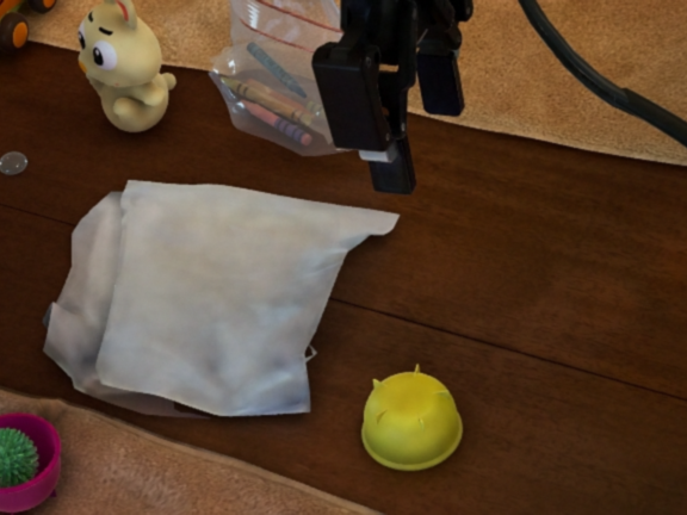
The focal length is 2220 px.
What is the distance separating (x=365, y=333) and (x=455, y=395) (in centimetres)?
7.7

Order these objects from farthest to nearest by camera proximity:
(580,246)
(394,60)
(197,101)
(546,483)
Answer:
1. (197,101)
2. (580,246)
3. (546,483)
4. (394,60)

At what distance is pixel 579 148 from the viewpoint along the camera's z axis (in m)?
1.47

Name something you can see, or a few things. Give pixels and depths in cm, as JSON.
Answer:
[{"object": "cream bunny toy", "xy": [123, 78], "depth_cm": 147.8}, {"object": "crumpled white sheet", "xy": [179, 259], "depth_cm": 141.8}, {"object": "yellow bowl", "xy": [416, 402], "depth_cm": 129.4}, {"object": "green spiky ball", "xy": [17, 464], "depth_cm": 128.7}]

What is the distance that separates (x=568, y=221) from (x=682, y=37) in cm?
18.8

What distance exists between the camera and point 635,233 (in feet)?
4.66

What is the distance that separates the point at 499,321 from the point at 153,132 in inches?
11.91

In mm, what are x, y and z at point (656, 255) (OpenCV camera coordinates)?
(198, -1, 1404)

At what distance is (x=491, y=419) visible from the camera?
52.14 inches

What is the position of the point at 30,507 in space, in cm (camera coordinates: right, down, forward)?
(-18.2, 14.5, 129.3)

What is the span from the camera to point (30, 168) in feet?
4.99

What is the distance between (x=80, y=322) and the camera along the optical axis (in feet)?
4.55

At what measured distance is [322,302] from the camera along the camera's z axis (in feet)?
4.48

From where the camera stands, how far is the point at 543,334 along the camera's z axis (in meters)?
1.37

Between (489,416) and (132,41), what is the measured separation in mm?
356

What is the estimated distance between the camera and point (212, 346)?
1372mm

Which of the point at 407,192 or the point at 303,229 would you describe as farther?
the point at 303,229

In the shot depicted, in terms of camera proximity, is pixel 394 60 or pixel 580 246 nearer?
pixel 394 60
